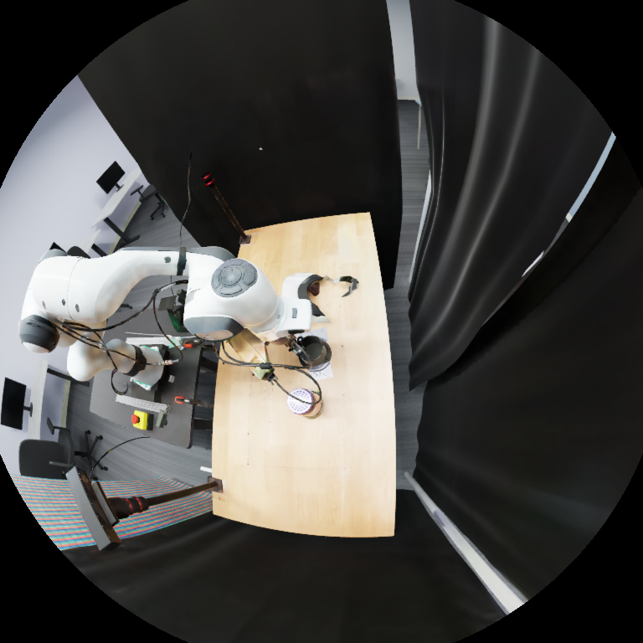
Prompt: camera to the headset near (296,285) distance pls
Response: roughly 781 mm

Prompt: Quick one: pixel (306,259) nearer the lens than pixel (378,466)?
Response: no

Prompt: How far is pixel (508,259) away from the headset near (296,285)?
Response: roughly 616 mm

